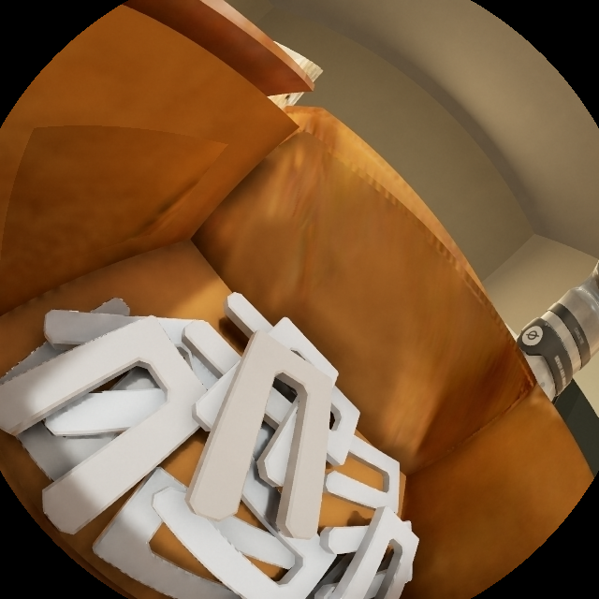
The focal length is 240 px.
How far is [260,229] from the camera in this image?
3.56 inches

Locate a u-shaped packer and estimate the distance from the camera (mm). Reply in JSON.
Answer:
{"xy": [230, 463], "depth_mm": 36}

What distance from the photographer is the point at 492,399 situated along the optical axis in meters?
0.072

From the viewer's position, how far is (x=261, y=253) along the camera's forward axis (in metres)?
0.092

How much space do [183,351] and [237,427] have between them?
3.0 centimetres

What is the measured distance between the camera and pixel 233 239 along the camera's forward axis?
95 millimetres

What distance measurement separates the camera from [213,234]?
0.098 m

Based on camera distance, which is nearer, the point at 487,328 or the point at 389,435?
the point at 487,328

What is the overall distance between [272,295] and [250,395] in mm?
51

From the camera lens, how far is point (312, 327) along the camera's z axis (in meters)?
0.093

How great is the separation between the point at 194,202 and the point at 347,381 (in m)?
0.093

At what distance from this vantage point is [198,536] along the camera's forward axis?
1.15 inches

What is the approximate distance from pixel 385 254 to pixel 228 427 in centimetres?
7.0

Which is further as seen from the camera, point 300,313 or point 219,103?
point 300,313

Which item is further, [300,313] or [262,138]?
[300,313]

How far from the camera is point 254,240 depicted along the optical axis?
0.303 ft

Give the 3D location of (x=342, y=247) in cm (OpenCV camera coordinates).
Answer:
(1.5, -1.8, 8.2)

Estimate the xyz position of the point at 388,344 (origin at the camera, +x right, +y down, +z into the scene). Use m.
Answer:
(0.034, 0.017, 0.084)
